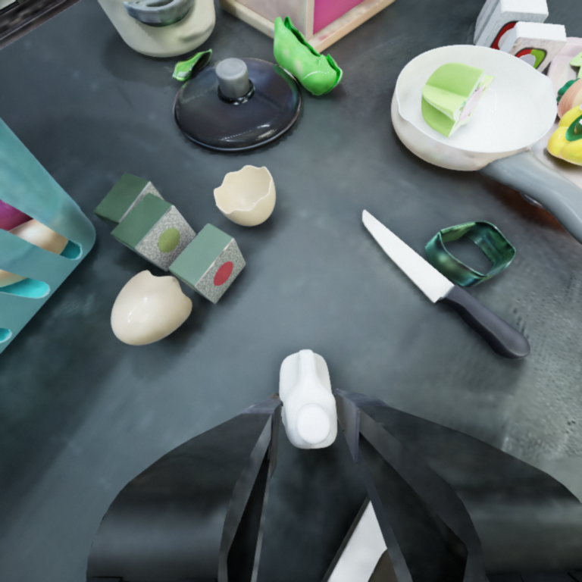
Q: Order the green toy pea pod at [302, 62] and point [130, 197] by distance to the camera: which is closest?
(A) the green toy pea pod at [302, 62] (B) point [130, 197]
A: B
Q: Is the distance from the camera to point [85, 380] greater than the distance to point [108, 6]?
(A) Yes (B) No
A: B
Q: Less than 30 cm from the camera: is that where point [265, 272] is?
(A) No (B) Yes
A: B
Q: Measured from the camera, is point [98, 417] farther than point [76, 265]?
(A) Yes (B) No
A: B
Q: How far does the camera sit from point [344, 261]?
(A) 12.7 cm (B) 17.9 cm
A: B
